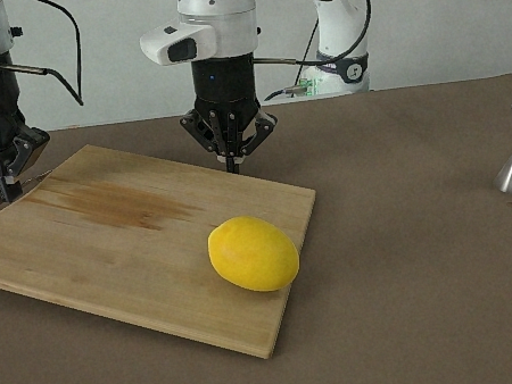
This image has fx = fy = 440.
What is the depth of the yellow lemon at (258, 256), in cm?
41.2
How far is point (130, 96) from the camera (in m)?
1.356
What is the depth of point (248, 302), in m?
0.399
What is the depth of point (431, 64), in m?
1.654
